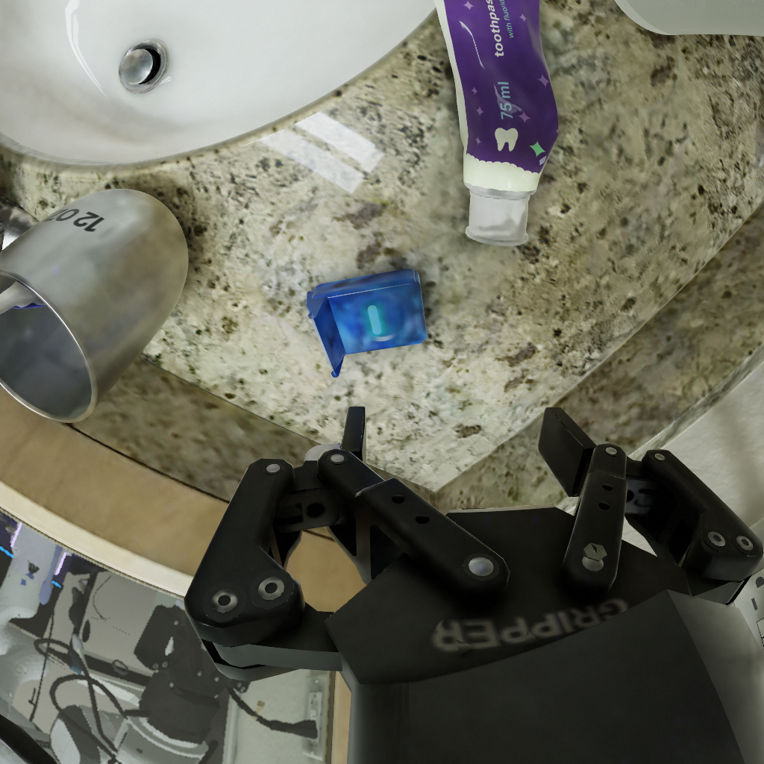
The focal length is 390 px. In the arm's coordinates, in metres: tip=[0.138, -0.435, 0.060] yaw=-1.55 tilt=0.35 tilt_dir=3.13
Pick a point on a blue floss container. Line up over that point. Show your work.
Blue floss container: at (333, 315)
Spot straight below the gripper: (435, 318)
Offset right in the picture ≈ -0.059 m
Offset up in the picture ≈ 0.011 m
Picture right, in the arm's axes = (cos(yaw), sin(yaw)) = (cos(-1.55), sin(-1.55)) = (0.021, -1.000)
Picture up, in the arm's axes = (-sin(yaw), cos(yaw)) = (1.000, 0.021)
Move = offset right · picture right + offset up · picture up = -0.059 · (0.021, -1.000) + 0.011 · (1.000, 0.021) = (0.010, 0.059) m
Target = tip + move = (0.138, -0.435) + (0.010, 0.059) = (0.148, -0.376) m
Distance to move = √(0.010² + 0.059²) = 0.060 m
Lined up already (within 0.02 m)? 0.060 ≥ 0.02, so no
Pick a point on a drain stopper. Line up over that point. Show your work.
Drain stopper: at (137, 68)
Spot straight below the gripper: (435, 318)
Offset right in the picture ≈ -0.253 m
Offset up in the picture ≈ 0.188 m
Picture right, in the arm's axes = (cos(yaw), sin(yaw)) = (cos(-1.55), sin(-1.55)) = (0.021, -1.000)
Picture up, in the arm's axes = (-sin(yaw), cos(yaw)) = (1.000, 0.021)
Move = offset right · picture right + offset up · picture up = -0.253 · (0.021, -1.000) + 0.188 · (1.000, 0.021) = (0.183, 0.257) m
Target = tip + move = (0.138, -0.435) + (0.183, 0.257) = (0.321, -0.178) m
Distance to move = √(0.183² + 0.257²) = 0.315 m
Lined up already (within 0.02 m)? 0.315 ≥ 0.02, so no
